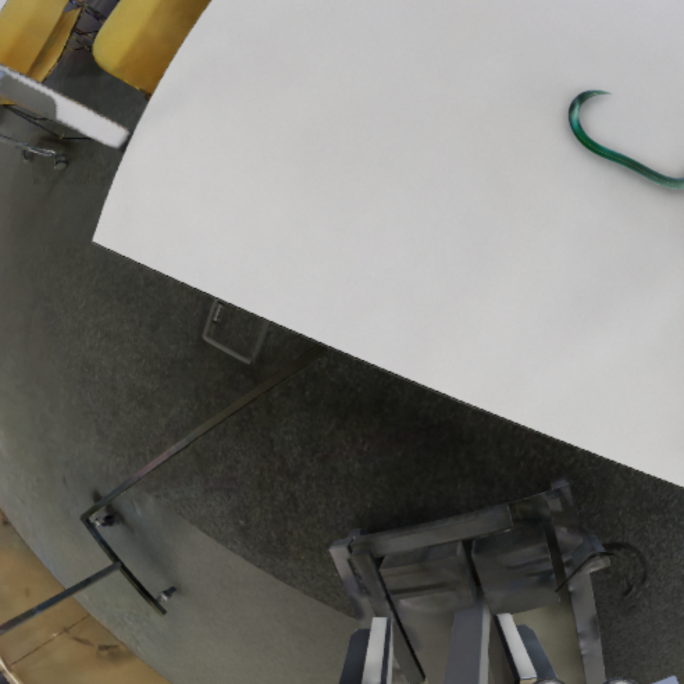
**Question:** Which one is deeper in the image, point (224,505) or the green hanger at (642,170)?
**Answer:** That would be point (224,505).

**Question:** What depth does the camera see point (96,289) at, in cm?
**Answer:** Its depth is about 142.1 centimeters.

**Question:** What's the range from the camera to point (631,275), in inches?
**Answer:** The camera is 8.8 inches from point (631,275).

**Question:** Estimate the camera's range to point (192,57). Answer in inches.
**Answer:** The camera is 14.0 inches from point (192,57).

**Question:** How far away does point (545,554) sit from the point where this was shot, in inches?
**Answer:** That's 28.2 inches.

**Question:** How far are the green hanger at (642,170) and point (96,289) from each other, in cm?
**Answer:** roughly 170.5 centimeters

